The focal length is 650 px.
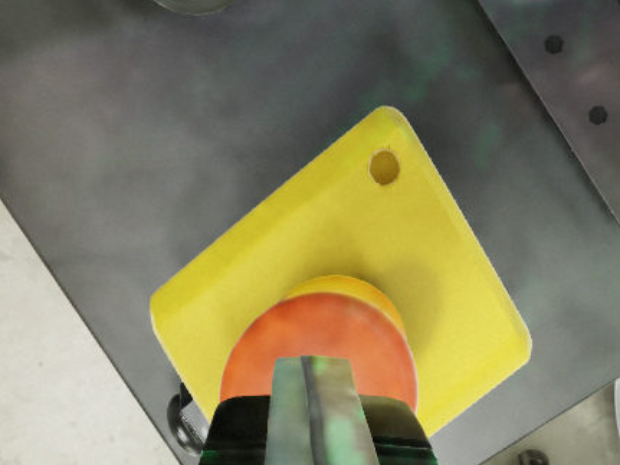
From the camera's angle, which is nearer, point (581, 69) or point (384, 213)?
point (384, 213)

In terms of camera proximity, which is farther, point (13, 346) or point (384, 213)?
point (13, 346)

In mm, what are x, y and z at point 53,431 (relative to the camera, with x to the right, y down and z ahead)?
(-409, 317, 1013)

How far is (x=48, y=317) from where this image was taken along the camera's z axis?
1.01m

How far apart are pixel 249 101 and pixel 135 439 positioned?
92.4 cm

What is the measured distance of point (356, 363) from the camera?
11.0cm

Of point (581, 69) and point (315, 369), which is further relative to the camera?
point (581, 69)

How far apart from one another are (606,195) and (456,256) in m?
0.08

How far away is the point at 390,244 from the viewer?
0.15 metres

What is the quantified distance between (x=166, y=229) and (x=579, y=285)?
13.5 cm

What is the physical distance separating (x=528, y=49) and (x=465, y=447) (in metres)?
0.13

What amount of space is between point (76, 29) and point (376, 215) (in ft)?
0.41

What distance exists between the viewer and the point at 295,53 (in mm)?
213

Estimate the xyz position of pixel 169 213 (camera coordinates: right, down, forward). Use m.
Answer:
(-0.046, -0.006, 0.212)

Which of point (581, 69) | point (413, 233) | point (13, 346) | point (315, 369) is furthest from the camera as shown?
point (13, 346)

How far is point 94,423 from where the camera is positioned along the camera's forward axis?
1.01m

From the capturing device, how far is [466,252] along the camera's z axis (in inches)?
5.97

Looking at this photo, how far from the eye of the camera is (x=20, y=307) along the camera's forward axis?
1.01 meters

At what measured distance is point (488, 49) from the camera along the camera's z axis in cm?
21.3

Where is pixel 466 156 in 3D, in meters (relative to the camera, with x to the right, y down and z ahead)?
(0.050, -0.024, 0.213)

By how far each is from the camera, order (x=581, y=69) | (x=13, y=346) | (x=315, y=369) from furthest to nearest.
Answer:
(x=13, y=346) → (x=581, y=69) → (x=315, y=369)

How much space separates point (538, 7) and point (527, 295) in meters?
0.09

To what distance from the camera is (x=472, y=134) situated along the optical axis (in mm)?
213
